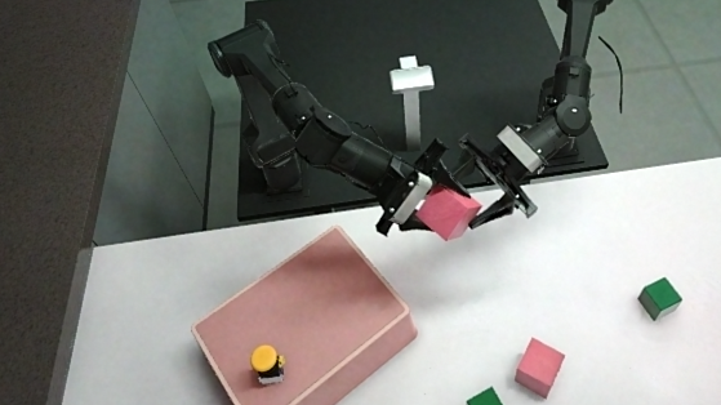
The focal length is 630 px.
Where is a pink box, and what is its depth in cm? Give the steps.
Position in the image: (348, 311)
Edges: (227, 393), (388, 281)
Size in pixels = √((388 - 227)² + (393 - 281)²) = 196 px
Real size ≈ 30.0 cm
Depth = focal length · real size / size in pixels = 630 · 30.0 / 196 = 96.4 cm
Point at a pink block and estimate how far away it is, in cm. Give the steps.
Position in the image: (537, 359)
Edges: (528, 389), (550, 347)
Size in pixels = √((550 - 528)² + (389 - 347)²) = 47 px
Real size ≈ 8.1 cm
Depth = focal length · real size / size in pixels = 630 · 8.1 / 47 = 108.6 cm
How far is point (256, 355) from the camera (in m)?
0.919
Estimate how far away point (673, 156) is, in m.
2.245
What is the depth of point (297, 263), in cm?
109.2
